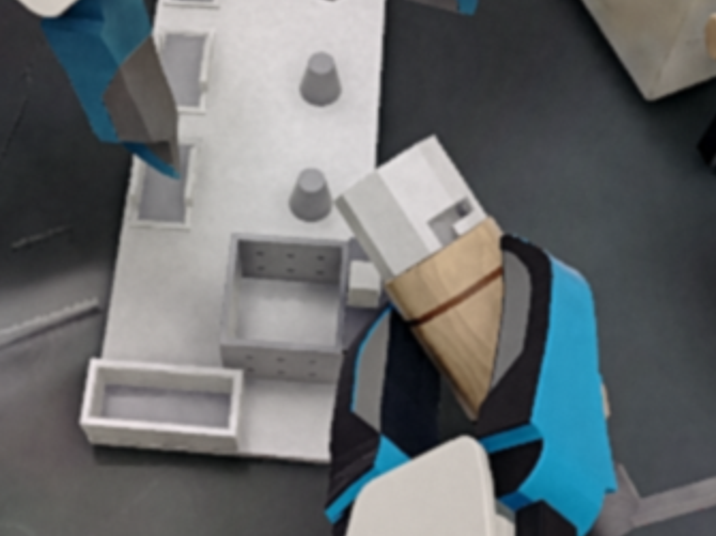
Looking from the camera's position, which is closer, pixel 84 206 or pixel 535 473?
pixel 535 473

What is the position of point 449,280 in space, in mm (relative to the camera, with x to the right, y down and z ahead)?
(32, 4, 414)

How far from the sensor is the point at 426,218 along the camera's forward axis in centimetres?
41.7

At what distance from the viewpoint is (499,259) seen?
16.61 inches

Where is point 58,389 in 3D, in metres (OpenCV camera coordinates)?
(-0.152, 0.062, 0.586)

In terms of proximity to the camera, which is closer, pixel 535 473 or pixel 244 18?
pixel 535 473

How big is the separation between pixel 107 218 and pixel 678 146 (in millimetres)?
318

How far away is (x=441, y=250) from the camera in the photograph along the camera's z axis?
1.363ft

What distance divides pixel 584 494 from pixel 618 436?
25.5 cm

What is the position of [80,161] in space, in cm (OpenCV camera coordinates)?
(-15.4, -5.9, 64.0)

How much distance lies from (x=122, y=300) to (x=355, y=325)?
13.2cm

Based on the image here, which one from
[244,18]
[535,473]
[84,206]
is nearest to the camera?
[535,473]

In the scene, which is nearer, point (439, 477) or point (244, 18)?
point (439, 477)

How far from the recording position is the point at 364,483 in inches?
15.10

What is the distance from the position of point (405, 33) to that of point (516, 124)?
0.281ft

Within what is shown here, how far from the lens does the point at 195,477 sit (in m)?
0.572

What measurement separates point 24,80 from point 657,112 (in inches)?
14.18

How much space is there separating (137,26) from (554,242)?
28.5cm

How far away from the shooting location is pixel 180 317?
0.596 meters

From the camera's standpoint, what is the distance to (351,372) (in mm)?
430

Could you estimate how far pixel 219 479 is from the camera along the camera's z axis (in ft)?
1.877

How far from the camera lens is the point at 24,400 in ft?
1.908

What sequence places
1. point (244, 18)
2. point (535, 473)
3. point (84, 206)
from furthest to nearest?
1. point (244, 18)
2. point (84, 206)
3. point (535, 473)
